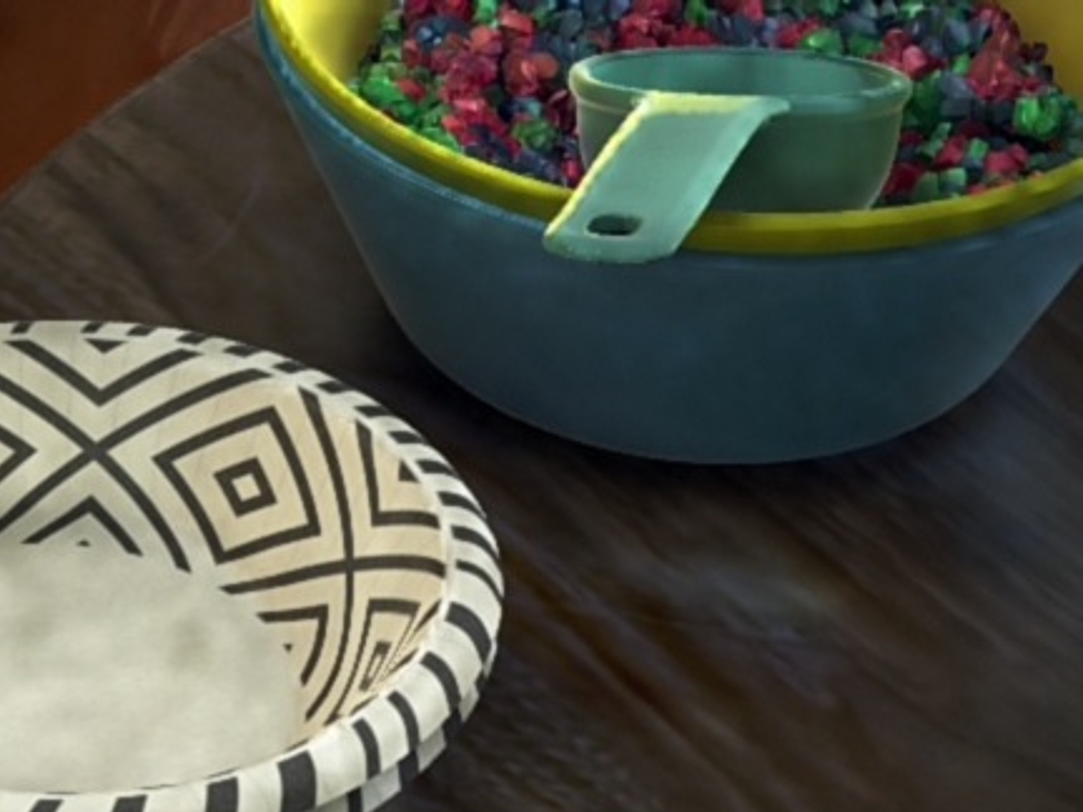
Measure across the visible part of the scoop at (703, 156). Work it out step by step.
Actual size ≈ 5.7 cm
Edges: (581, 156), (894, 156)
Apparent size = 894 - 581 = 313 px
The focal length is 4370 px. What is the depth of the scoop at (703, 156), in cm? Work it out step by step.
Depth = focal length * actual size / apparent size = 4370 * 5.7 / 313 = 79.6 cm
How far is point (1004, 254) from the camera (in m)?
0.757
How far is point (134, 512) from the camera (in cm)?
77.7
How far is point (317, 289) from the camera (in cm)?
86.0
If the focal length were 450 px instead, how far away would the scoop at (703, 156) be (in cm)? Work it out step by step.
Depth = focal length * actual size / apparent size = 450 * 5.7 / 313 = 8.2 cm
